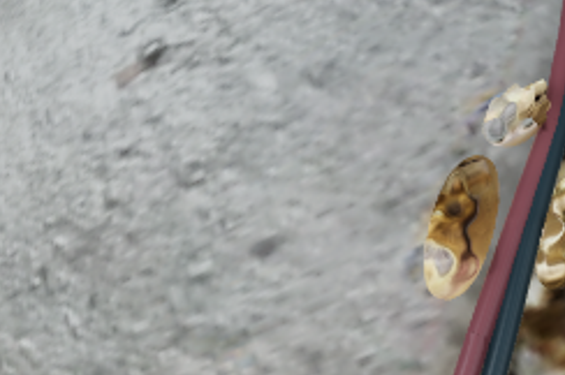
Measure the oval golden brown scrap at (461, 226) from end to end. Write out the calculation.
Physical span ~ 8.4 cm
Endpoints: (438, 298), (484, 157)
Span in pixels = sqrt((484 - 438)**2 + (298 - 157)**2) = 148 px
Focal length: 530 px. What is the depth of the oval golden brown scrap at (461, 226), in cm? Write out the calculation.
Distance = focal length * physical span / span in pixels = 530 * 8.4 / 148 = 30.1 cm
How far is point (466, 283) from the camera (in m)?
0.28
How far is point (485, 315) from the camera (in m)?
0.27
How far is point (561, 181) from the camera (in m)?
0.28
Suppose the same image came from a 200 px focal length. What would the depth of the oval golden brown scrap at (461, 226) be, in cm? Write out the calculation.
Distance = focal length * physical span / span in pixels = 200 * 8.4 / 148 = 11.4 cm
